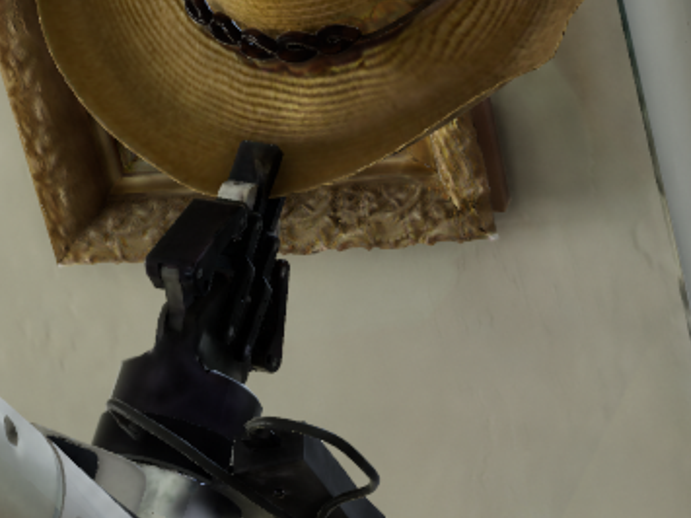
- Looking at this photo, what's the depth of the surface at (x=197, y=324)?
- 1.41 meters
- For my depth test, please say which of the surface at (x=53, y=224) and the surface at (x=368, y=156) is the farther object.
- The surface at (x=53, y=224)
- How far is the surface at (x=197, y=324) from the surface at (x=267, y=310)?
- 0.09 meters
